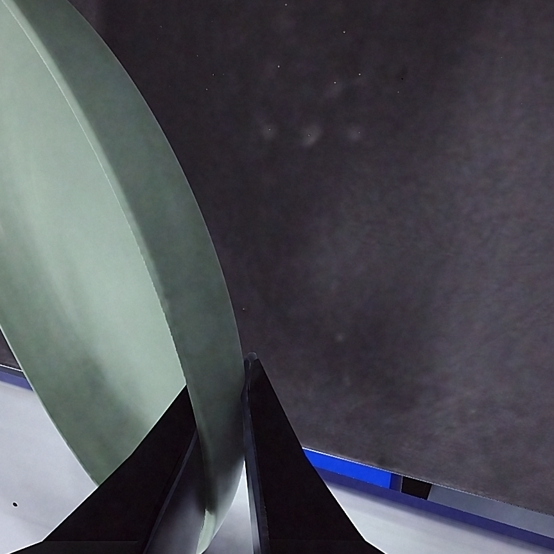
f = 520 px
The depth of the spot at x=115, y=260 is 6.8 inches.
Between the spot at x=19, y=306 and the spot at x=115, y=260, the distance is 4.3 inches.
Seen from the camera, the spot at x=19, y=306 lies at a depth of 9.9 inches.
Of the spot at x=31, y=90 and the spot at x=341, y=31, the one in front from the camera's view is the spot at x=31, y=90.
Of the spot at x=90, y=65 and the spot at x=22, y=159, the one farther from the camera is the spot at x=22, y=159.
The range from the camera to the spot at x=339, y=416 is 13.8 inches.
